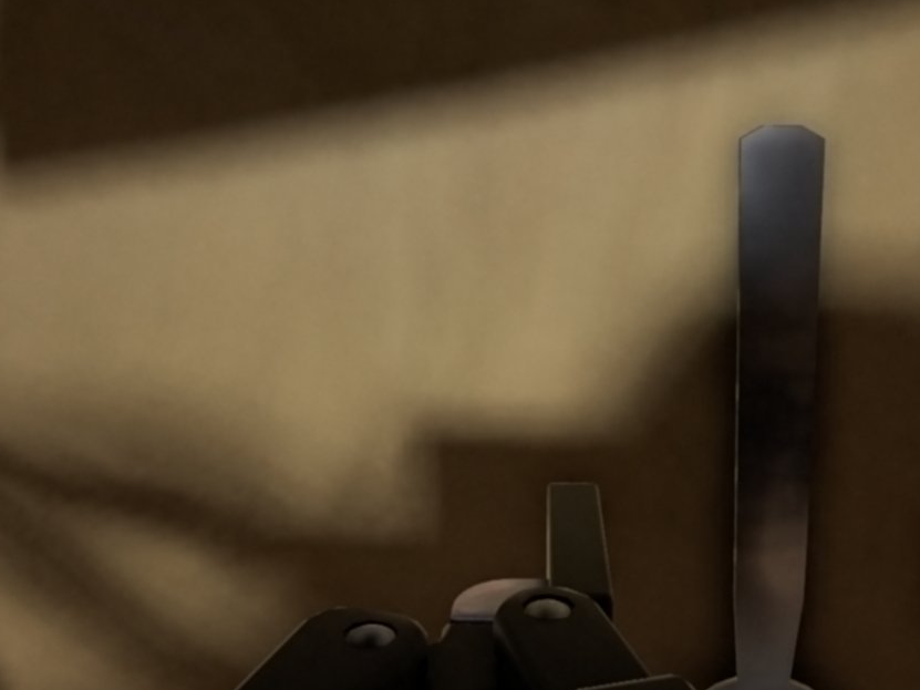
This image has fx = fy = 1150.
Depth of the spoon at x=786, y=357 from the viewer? About 18.2 cm.
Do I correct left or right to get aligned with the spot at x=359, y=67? Left, no doubt.
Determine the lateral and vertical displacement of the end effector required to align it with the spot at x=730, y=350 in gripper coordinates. You'd move 0.2 cm left and 2.3 cm up.
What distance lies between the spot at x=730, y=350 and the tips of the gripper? About 3.5 cm straight-line.
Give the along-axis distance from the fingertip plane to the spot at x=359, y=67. That'd be 2.7 cm.
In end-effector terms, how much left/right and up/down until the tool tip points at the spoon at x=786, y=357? Correction is 0.6 cm right and 2.4 cm up.
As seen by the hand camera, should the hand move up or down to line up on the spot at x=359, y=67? Up, in the camera frame.
